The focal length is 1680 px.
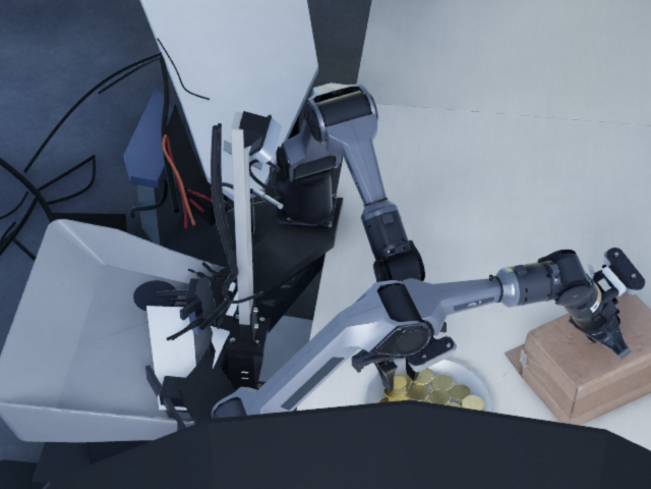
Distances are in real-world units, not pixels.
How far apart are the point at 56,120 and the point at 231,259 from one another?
1.86m

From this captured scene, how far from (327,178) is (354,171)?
33.2cm

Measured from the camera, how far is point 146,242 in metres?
2.86

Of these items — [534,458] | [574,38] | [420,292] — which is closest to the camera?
[534,458]

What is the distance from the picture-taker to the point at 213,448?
114.1 centimetres

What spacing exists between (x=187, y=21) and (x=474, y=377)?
5.089ft

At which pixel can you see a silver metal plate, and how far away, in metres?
(470,377), 2.655 metres

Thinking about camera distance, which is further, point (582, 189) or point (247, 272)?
point (582, 189)

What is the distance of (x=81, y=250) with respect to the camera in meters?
2.88

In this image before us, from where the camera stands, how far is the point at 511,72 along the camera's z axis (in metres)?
3.22

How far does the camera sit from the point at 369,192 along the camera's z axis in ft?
8.18

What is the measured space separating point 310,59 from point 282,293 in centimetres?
97.8

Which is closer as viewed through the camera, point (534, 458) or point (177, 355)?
point (534, 458)

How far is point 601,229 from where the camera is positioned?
114.52 inches

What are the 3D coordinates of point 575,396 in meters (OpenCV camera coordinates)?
(0.377, 0.230, 2.531)

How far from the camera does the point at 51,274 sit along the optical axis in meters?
2.80

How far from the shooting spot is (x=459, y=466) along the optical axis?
1123 millimetres

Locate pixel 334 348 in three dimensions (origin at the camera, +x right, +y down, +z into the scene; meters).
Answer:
(0.012, 0.144, 2.309)
